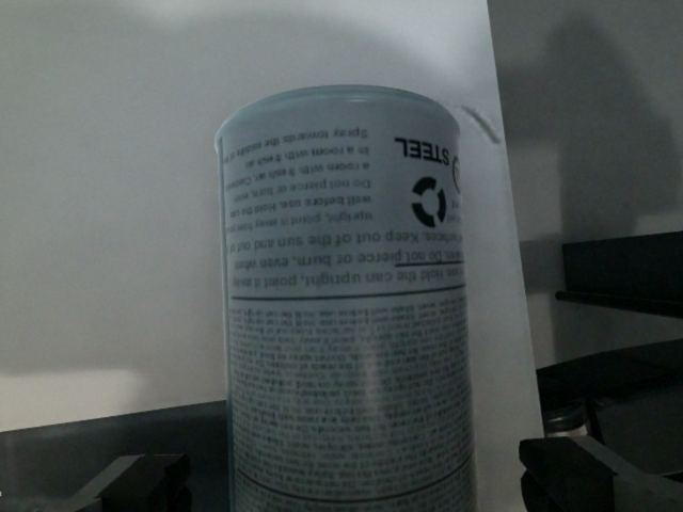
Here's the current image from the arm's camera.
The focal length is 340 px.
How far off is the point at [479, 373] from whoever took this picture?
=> Close to 12.9cm.
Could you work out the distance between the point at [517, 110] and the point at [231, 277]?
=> 103.8cm or so.
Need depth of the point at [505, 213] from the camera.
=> Approximately 13.1cm.
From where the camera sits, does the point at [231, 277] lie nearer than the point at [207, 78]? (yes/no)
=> yes
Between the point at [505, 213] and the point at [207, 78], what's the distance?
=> It's about 12.6cm.
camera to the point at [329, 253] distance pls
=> That's 6.5cm.
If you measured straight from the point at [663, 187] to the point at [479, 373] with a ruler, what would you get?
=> The distance is about 112.9cm.
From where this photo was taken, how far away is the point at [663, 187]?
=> Its depth is about 90.0cm.
